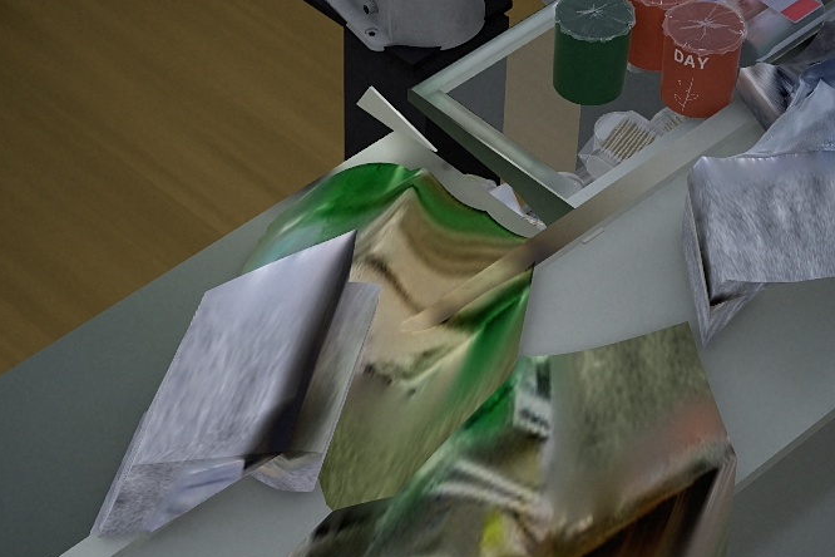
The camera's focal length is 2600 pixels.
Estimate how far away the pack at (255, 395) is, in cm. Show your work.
True size ≈ 14.9 cm
Endpoints: (173, 359), (333, 431)
Size in pixels = sqrt((333 - 173)^2 + (431 - 359)^2) = 175 px
Depth = focal length * true size / size in pixels = 2600 * 14.9 / 175 = 221.4 cm
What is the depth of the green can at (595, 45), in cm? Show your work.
True size ≈ 7.5 cm
Endpoints: (554, 45), (630, 45)
Size in pixels = 630 - 554 = 76 px
Depth = focal length * true size / size in pixels = 2600 * 7.5 / 76 = 256.6 cm
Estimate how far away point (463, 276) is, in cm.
241.8
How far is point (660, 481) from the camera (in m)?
2.192
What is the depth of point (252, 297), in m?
2.247
